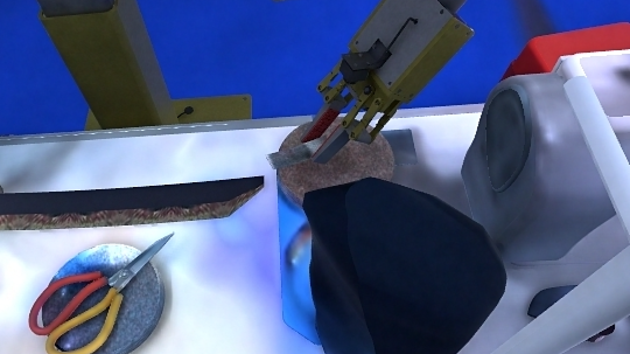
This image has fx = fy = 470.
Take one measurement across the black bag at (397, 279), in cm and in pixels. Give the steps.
Actual span ≈ 19.8 cm
Endpoints: (311, 289), (503, 267)
Span in the image = √((503 - 311)² + (289 - 267)²) = 193 px
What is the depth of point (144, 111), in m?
1.017
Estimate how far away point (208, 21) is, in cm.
201.8
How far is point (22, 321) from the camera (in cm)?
60.6
